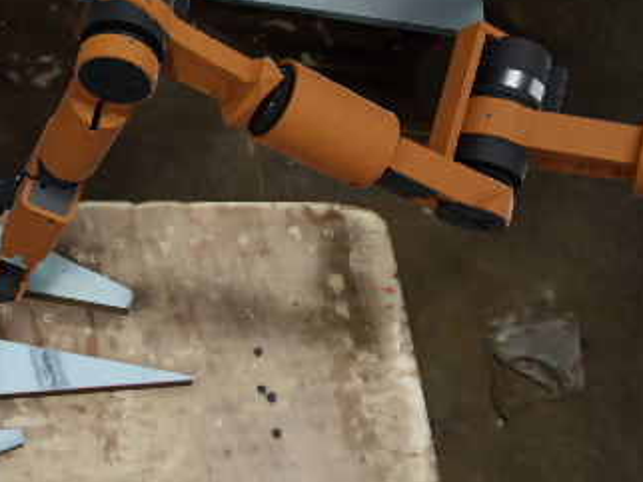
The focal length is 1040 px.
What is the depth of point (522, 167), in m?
0.780
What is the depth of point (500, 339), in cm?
209.7
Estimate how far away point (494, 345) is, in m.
2.097
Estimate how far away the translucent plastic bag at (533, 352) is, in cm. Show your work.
True size ≈ 17.6 cm
Edges: (526, 316), (543, 399)
Size in the image = √((543 - 526)² + (399 - 316)²) = 85 px
Distance = focal length × true size / size in the image = 1040 × 17.6 / 85 = 215.3 cm
